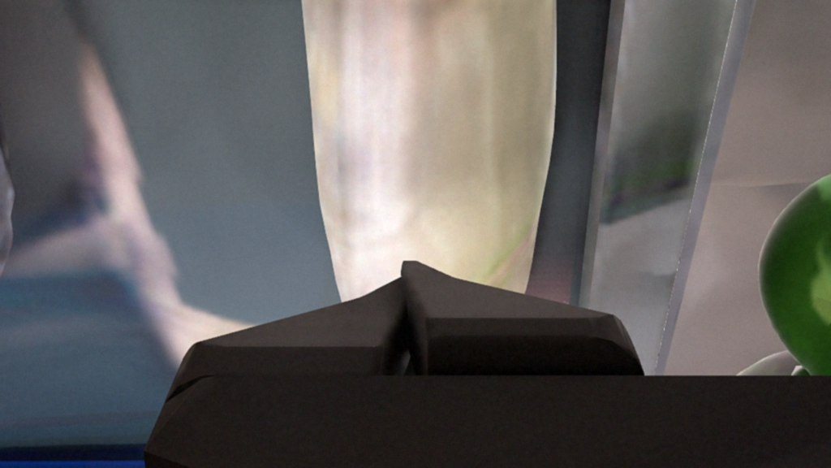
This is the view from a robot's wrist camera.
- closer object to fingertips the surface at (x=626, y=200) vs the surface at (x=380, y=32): The surface at (x=380, y=32)
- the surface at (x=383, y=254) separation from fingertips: 8 centimetres
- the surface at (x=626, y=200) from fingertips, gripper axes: Right by 6 centimetres, down by 2 centimetres, forward by 11 centimetres
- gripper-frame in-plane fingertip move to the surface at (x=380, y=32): Left by 1 centimetre and up by 4 centimetres
